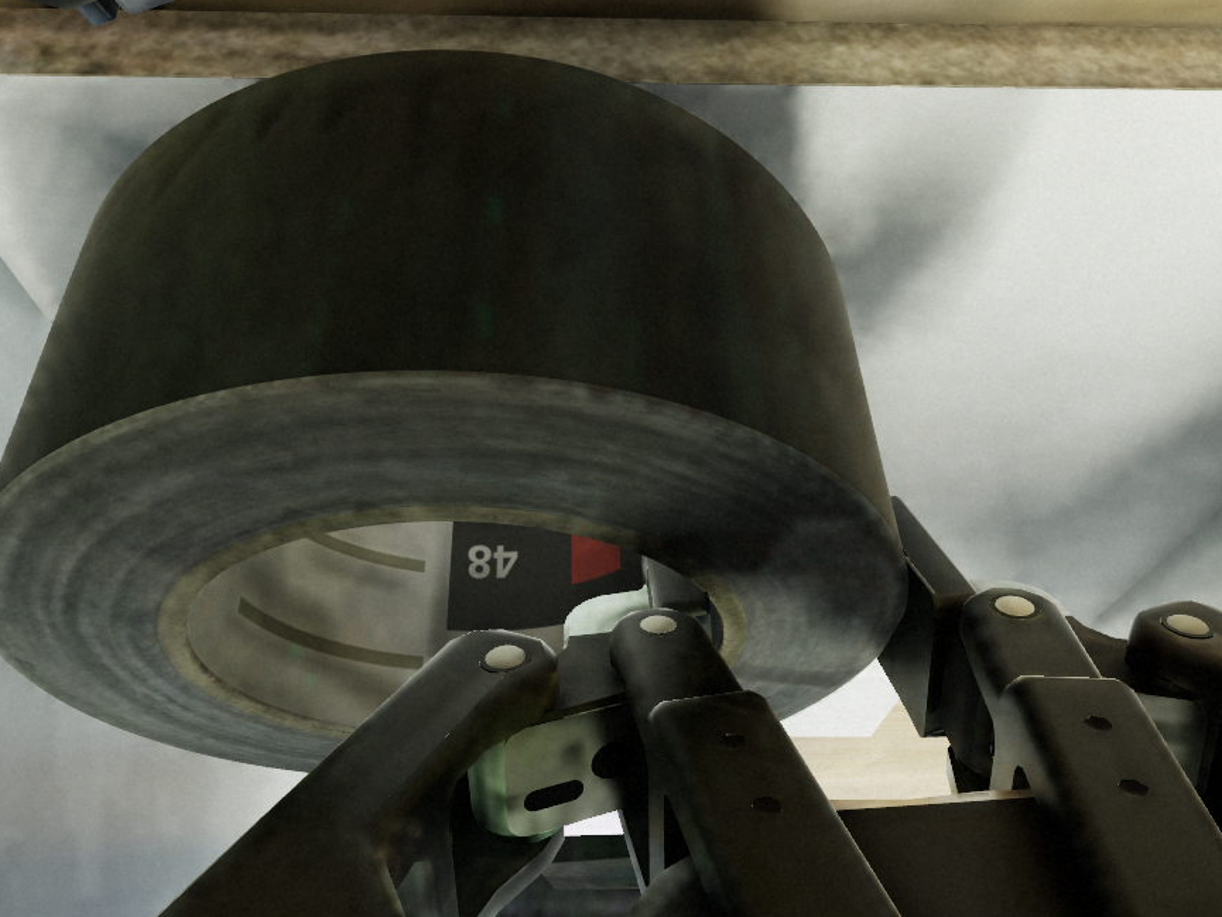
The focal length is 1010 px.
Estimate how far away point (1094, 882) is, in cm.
7.9
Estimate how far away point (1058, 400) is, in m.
0.24
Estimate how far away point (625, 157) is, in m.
0.12
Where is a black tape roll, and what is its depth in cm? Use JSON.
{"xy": [236, 437], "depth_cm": 10.2}
